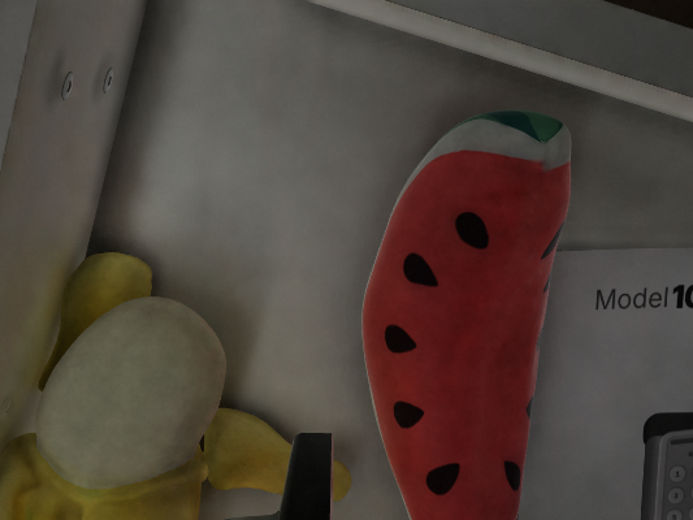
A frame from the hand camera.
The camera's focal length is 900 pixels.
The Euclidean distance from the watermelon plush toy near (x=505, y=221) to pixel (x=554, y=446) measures 10.6 cm.
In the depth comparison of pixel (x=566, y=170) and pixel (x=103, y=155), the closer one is pixel (x=566, y=170).
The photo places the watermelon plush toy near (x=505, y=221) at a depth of 22.3 cm.
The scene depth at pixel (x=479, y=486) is 25.1 cm.
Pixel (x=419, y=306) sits 24.0 cm from the camera.
